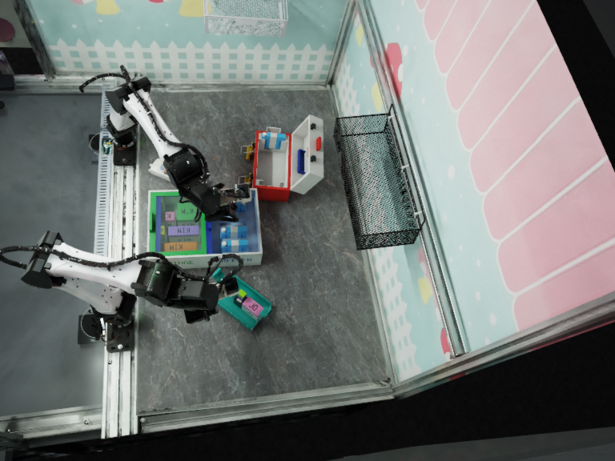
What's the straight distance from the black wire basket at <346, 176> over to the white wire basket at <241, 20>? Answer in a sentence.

The distance is about 0.60 m.

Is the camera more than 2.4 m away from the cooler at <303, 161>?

No.

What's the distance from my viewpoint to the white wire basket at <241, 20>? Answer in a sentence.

I'd estimate 1.42 m.

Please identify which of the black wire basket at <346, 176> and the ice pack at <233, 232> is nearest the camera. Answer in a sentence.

I'd say the black wire basket.

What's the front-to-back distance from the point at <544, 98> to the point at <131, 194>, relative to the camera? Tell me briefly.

0.76 m behind.

